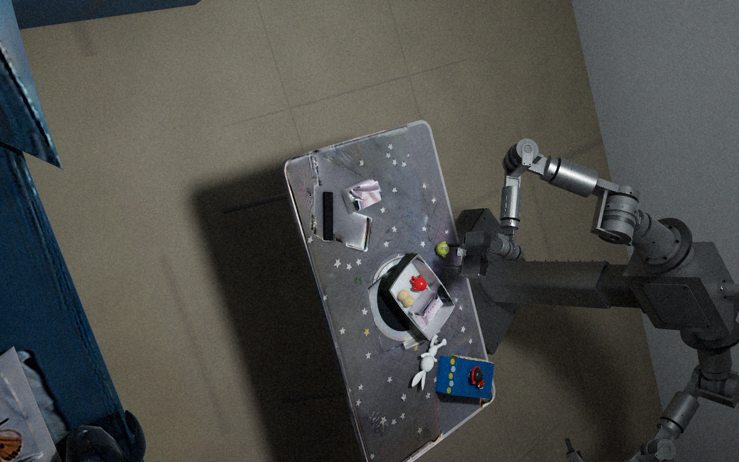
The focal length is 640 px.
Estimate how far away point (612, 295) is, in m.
2.607
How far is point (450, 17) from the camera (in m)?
3.676
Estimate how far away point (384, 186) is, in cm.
237.0
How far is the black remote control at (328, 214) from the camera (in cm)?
218.1
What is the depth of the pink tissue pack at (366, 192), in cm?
237.0
